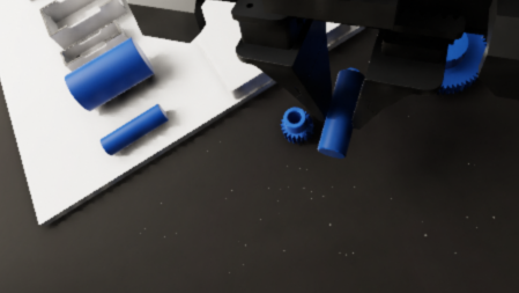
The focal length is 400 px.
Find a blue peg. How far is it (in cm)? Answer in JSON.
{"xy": [338, 137], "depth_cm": 22.0}
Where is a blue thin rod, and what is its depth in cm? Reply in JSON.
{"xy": [142, 129], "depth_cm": 29.6}
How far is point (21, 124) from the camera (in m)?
0.335
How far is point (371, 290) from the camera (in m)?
0.236
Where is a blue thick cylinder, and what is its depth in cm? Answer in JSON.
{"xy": [115, 65], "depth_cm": 30.2}
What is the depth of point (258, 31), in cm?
17.5
